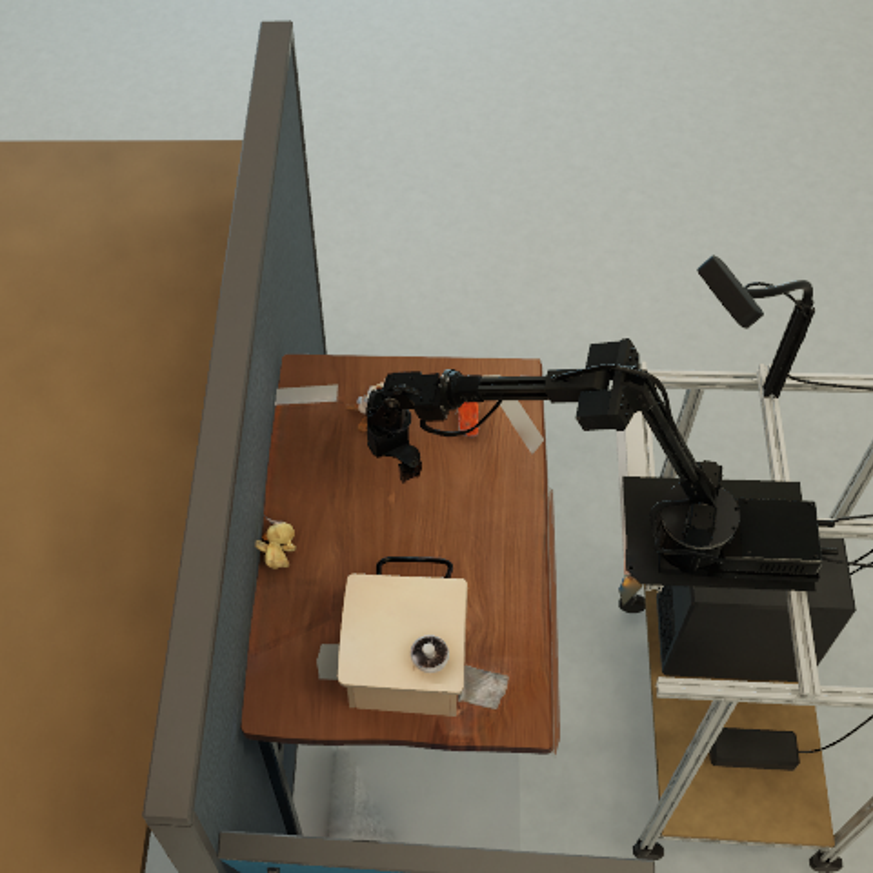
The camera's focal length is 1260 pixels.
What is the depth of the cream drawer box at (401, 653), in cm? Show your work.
Actual size ≈ 17.0 cm
Edge pixels: (399, 710), (405, 576)
Apparent size = √((405 − 399)² + (710 − 576)²) = 134 px
Distance from the camera = focal length × actual size ÷ apparent size = 1260 × 17.0 ÷ 134 = 159.9 cm
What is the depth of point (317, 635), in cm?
167.8
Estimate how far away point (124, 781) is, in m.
1.668
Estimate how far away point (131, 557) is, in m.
1.848
